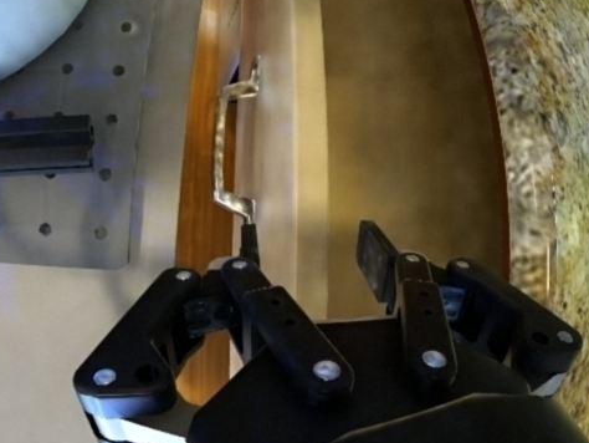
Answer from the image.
Operator: For the fingertips, which is closer: the surface at column 522, row 188 or the surface at column 1, row 86? Reply in plain English.
Robot: The surface at column 522, row 188 is nearest.
Operator: How far laterally do the gripper fingers have to travel to be aligned with the surface at column 406, row 147? Roughly is fine. Reply in plain English.
Robot: 4 in right.
Operator: How far ahead of the fingertips is the surface at column 406, row 147, measured along the gripper's pointing direction? Roughly is fine. Reply in plain English.
Robot: Estimated 6 in.
Operator: Figure out if the end effector must move up or down in its own image frame to point at the surface at column 406, row 147. Reply in plain English.
Robot: Move up in the image.
